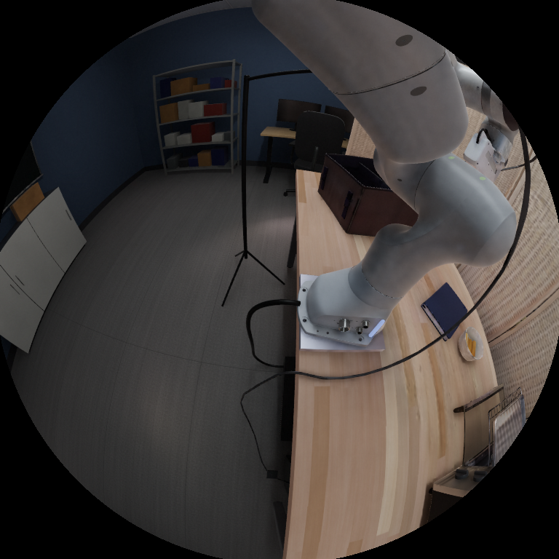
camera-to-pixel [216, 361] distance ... 107.5 cm
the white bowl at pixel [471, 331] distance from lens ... 40.6 cm
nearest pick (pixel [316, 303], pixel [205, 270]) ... pixel [316, 303]
